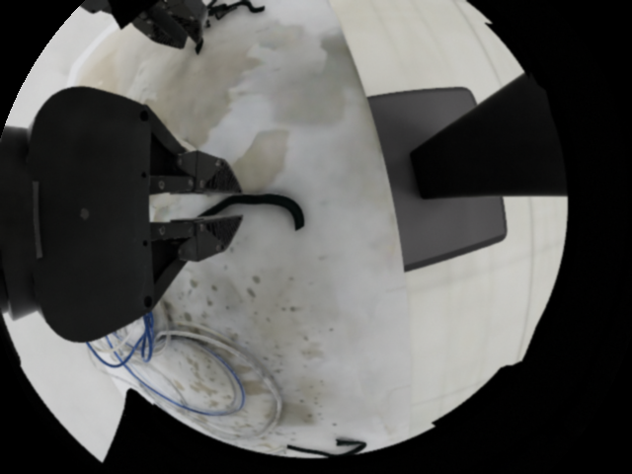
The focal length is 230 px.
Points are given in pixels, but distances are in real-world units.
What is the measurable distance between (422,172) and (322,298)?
0.494 m

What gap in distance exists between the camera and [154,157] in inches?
3.53

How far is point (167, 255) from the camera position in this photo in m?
0.105

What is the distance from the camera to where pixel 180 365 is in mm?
254

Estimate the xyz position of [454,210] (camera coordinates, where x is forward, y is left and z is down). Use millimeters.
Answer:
(613, -430, -81)

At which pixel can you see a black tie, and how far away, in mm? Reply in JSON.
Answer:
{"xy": [287, 201], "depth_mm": 199}

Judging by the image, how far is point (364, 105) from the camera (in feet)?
0.616

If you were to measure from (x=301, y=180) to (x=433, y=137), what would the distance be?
39.0cm

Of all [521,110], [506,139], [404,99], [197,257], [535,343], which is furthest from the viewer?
[404,99]

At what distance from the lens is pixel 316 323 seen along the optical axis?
0.221 meters

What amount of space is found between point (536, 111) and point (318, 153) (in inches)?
9.97

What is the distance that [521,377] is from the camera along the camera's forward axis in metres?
0.009

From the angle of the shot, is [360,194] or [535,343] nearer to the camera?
[535,343]

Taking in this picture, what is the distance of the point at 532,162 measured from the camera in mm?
172

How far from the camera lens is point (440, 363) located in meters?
0.964

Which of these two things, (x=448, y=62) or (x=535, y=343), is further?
(x=448, y=62)

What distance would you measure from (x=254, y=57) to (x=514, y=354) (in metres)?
1.784

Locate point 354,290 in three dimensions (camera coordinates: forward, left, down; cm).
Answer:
(21.3, -3.7, 5.2)

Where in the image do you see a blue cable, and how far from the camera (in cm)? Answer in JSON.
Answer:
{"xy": [149, 317], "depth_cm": 23.6}
